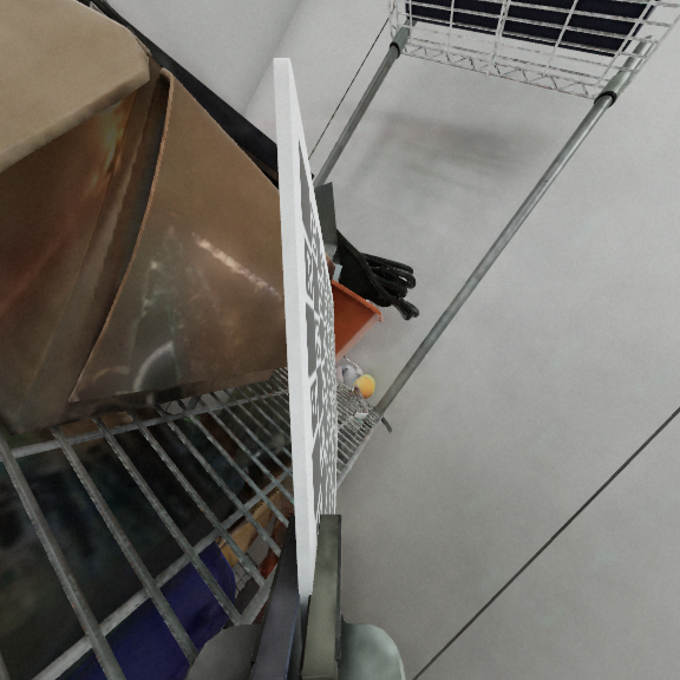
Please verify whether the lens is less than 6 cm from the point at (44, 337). No
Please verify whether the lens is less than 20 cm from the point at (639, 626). No
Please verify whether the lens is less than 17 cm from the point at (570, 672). No
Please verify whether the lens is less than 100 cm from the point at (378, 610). Yes
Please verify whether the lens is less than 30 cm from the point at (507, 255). No
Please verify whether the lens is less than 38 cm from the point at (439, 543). No
